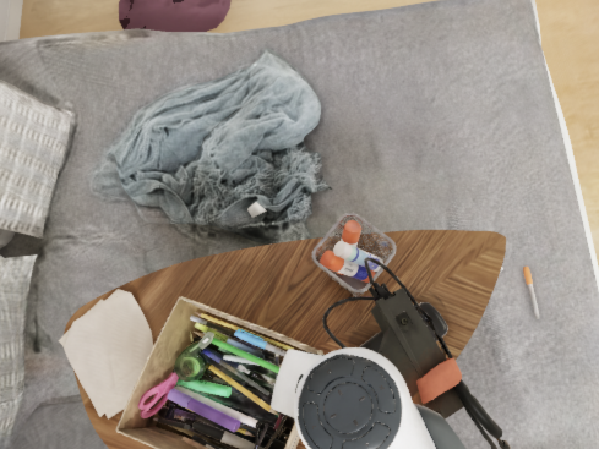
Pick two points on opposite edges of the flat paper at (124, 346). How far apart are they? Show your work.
Actual size ≈ 13.9 cm
Opposite edges: (77, 374), (151, 332)
Size in pixels = sqrt((151 - 77)^2 + (374 - 332)^2) = 85 px
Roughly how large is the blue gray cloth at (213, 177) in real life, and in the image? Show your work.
Actual size ≈ 53.8 cm
Opposite edges: (138, 212), (306, 135)
Size in pixels = sqrt((306 - 138)^2 + (212 - 135)^2) = 185 px
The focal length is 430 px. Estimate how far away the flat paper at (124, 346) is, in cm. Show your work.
Depth = focal length * actual size / size in pixels = 430 * 13.9 / 85 = 70.3 cm
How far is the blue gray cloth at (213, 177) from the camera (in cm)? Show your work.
Depth = focal length * actual size / size in pixels = 430 * 53.8 / 185 = 125.0 cm
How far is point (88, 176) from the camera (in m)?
1.29
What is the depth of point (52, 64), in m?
1.41
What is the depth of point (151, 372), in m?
0.62
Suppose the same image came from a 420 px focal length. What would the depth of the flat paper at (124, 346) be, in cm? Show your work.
Depth = focal length * actual size / size in pixels = 420 * 13.9 / 85 = 68.7 cm
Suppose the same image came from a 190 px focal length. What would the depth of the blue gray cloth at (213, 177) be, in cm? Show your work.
Depth = focal length * actual size / size in pixels = 190 * 53.8 / 185 = 55.3 cm
